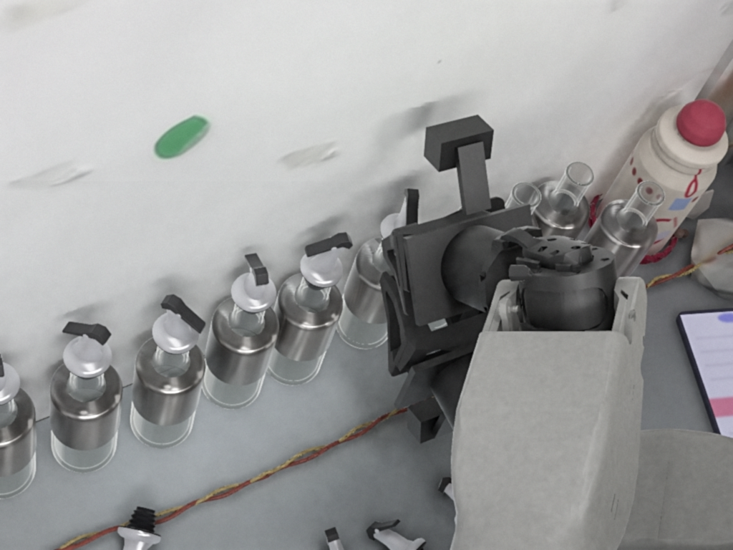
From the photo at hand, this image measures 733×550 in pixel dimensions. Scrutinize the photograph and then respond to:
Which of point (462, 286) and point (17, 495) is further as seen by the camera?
point (17, 495)

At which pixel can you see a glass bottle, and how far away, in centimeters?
(91,432), 96.2 centimeters

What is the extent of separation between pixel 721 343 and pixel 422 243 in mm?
443

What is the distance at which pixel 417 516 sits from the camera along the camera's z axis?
3.520ft

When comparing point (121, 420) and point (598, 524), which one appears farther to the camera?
point (121, 420)

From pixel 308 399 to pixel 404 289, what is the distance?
21.5 cm

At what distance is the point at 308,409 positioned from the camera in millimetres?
1103

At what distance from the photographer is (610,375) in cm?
73.2

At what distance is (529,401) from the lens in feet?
2.413

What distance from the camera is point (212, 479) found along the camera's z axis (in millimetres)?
1053

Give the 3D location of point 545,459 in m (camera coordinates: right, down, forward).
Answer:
(0.099, 0.102, 0.711)

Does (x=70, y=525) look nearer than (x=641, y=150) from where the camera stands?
Yes

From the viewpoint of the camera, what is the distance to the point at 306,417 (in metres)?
1.099

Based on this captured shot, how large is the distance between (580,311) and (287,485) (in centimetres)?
37.0

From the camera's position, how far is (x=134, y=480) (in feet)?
3.411

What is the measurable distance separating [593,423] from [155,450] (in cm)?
46.0

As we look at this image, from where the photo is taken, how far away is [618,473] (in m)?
0.734

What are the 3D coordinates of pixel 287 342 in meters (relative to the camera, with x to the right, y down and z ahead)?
(-0.064, 0.055, 1.047)
